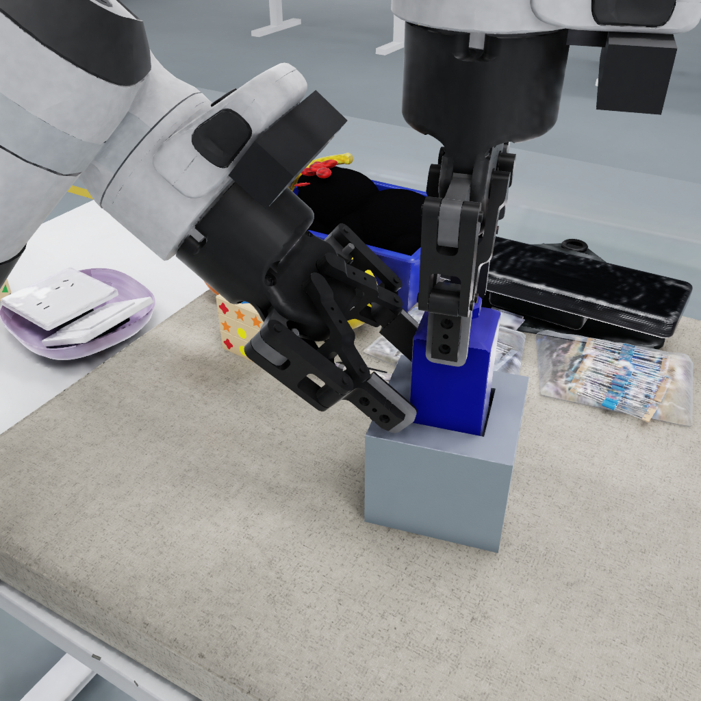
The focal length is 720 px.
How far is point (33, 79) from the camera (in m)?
0.287
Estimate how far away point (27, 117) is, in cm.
29.5
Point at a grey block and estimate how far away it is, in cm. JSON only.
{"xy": [422, 469], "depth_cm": 43.7}
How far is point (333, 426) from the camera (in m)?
0.558
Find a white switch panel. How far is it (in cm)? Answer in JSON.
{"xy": [102, 322], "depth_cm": 69.8}
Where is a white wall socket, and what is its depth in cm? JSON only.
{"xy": [84, 294], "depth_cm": 75.3}
